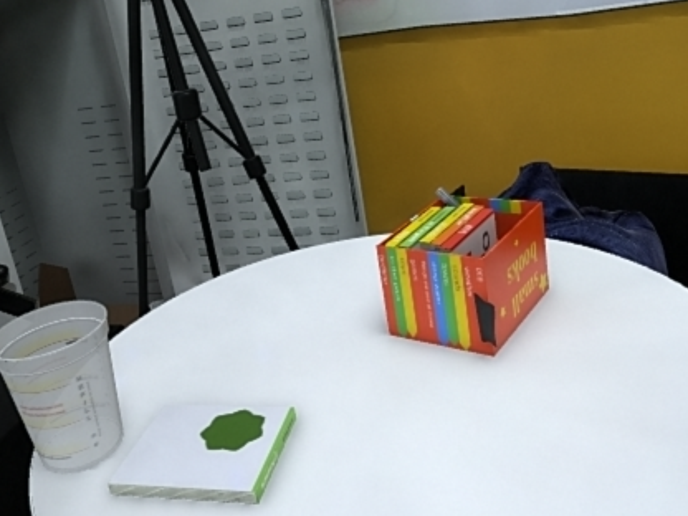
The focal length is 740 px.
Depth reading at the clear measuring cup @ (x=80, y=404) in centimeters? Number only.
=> 57.0
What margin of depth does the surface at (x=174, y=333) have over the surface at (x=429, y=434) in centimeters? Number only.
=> 21.0
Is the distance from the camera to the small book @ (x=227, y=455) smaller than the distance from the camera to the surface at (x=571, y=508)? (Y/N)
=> N
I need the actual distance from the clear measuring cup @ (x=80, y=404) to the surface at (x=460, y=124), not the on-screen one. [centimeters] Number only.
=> 153.9
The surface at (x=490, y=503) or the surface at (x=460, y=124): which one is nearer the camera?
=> surface at (x=490, y=503)
